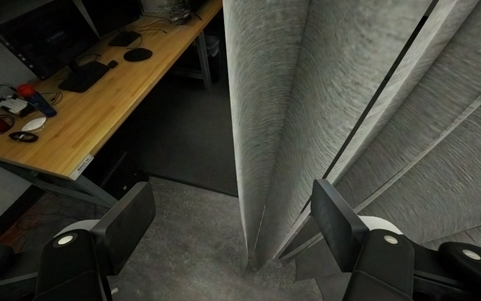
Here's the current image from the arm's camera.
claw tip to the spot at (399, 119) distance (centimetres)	28
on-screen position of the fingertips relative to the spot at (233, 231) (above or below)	above
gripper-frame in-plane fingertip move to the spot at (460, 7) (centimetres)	20 right, 12 up
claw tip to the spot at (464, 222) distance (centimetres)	42
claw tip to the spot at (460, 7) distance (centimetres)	26
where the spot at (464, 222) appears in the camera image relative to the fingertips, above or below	below
